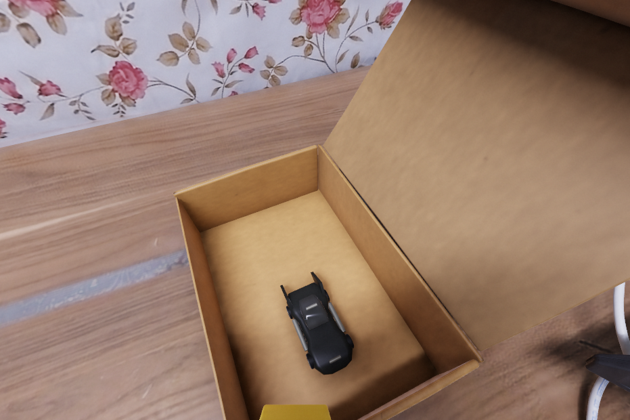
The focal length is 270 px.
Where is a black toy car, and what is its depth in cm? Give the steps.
Location: (319, 327)
Edge pixels: (297, 333), (338, 316)
Size in pixels = sqrt((338 - 297)^2 + (333 - 316)^2) = 44 px
Physical size: about 3.5 cm
Distance = focal length * physical size / size in pixels = 270 * 3.5 / 44 = 21.5 cm
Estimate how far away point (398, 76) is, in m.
0.19
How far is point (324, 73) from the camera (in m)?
0.47
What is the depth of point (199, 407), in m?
0.20
